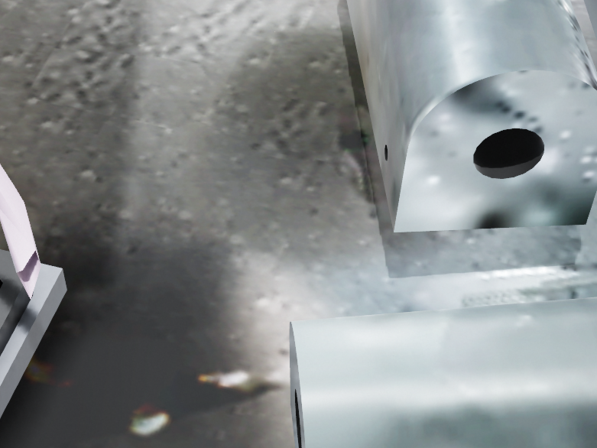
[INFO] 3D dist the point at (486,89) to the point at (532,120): 4.5 centimetres
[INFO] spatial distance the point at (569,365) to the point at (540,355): 1.8 centimetres
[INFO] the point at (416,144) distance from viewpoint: 90.5 centimetres
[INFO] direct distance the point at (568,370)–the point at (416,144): 18.3 centimetres
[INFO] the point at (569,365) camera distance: 81.5 centimetres
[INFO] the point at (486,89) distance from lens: 87.4 centimetres
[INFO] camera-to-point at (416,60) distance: 91.6 centimetres
